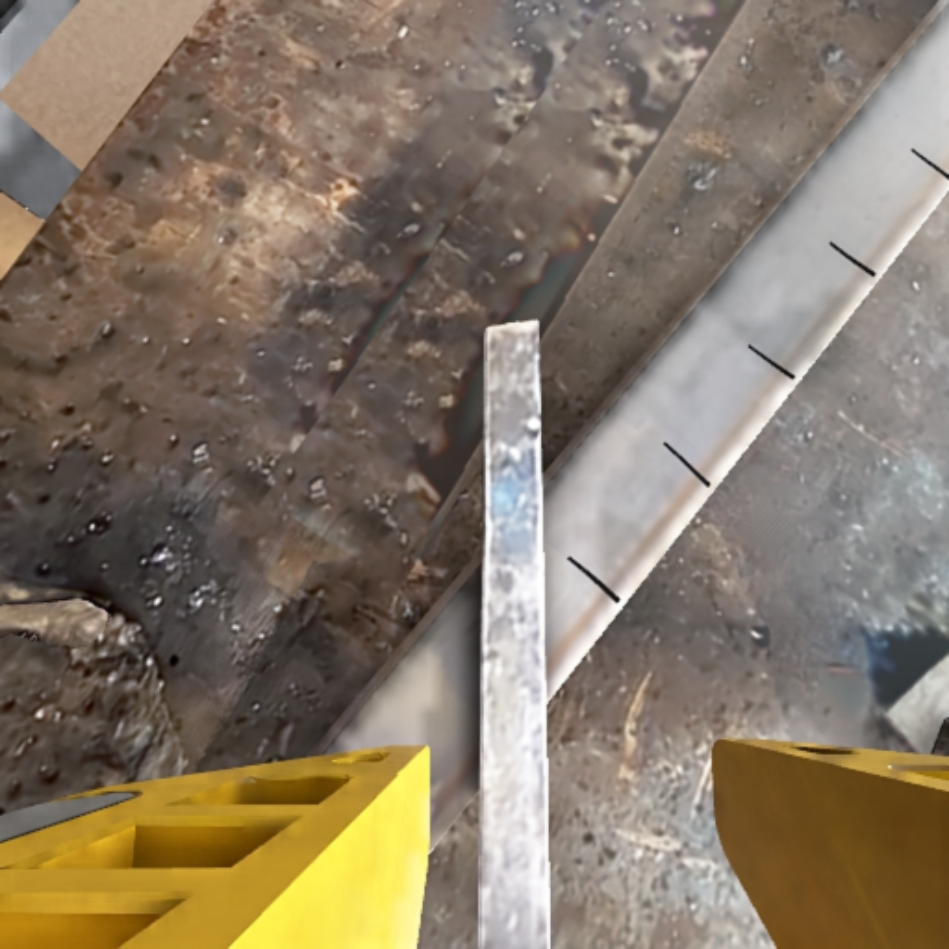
Question: How far forward must the end effector still travel before its fingertips draw even with the grey flat bar?
Answer: 6.7 cm.

Question: What is the forward (approach-axis) distance from the jaw tips to pixel (480, 877)?
Answer: 6.8 cm.

Question: sideways move needed to align with the grey rectangular beam at (690, 384)?
Answer: Right by 6.4 cm.

Question: State the lateral offset of pixel (480, 877) with respect to the gripper tips.
Answer: Left by 1.3 cm.

Question: how far sideways is pixel (707, 317) from the tool tip
Answer: Right by 7.2 cm.

Question: what in-plane offset gets the end effector aligned with pixel (714, 332) in the wrist cam view
Answer: Right by 7.4 cm, then up by 10.8 cm.

